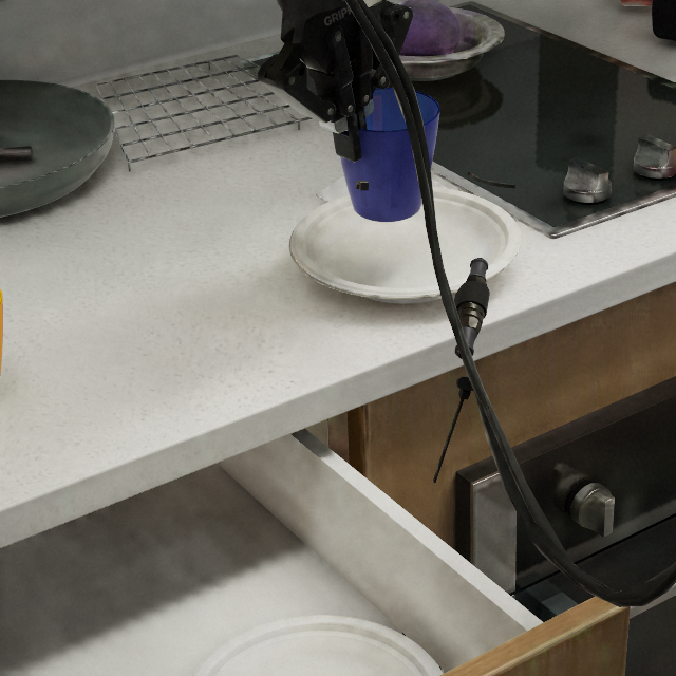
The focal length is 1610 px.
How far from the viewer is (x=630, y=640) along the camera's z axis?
57.01 inches

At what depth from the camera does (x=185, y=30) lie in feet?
5.494

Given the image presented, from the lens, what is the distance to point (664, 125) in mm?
1474

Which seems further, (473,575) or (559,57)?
(559,57)

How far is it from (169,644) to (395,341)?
0.881ft

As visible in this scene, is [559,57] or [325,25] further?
[559,57]

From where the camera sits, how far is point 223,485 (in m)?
1.292

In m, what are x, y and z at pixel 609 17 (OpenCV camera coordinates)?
(0.296, -0.348, 1.745)

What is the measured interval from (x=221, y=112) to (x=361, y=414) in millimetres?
479

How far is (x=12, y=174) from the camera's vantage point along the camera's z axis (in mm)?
1425

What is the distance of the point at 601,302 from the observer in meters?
1.244

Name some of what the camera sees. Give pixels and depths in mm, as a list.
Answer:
- oven knob (593,495): 1301 mm
- hob knob (592,182): 1329 mm

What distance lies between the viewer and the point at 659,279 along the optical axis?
1.273 m

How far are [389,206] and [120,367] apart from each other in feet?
0.739

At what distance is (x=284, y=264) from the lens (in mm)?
1272

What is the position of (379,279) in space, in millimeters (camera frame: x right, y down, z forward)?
(32, -44, 1218)

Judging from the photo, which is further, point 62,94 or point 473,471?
point 62,94

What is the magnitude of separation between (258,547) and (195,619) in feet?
0.300
